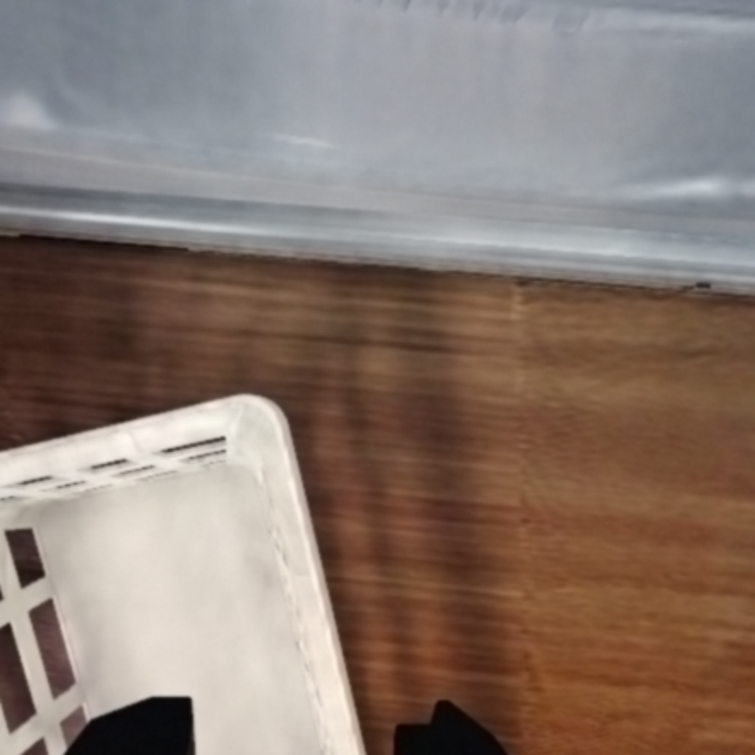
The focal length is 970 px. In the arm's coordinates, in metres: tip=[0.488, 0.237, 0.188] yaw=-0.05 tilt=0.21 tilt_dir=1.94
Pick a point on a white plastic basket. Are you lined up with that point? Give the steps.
White plastic basket: at (202, 624)
Spot straight below the gripper: (350, 509)
Offset right in the image ≈ -0.039 m
Offset up in the image ≈ -0.031 m
Image right, in the arm's axes = (cos(yaw), sin(yaw)) = (cos(-0.05), sin(-0.05)) = (0.999, -0.050)
Image up, in the arm's axes = (-sin(yaw), cos(yaw)) = (0.050, 0.999)
Move = offset right × image right + offset up × image up = -0.039 × (0.999, -0.050) + (-0.031) × (0.050, 0.999) = (-0.041, -0.029) m
New position = tip + move = (0.488, 0.237) + (-0.041, -0.029) = (0.447, 0.208) m
Length of the move = √((-0.041)² + (-0.029)²) = 0.050 m
Lined up (within 0.02 m)? 0.050 ≥ 0.02, so no
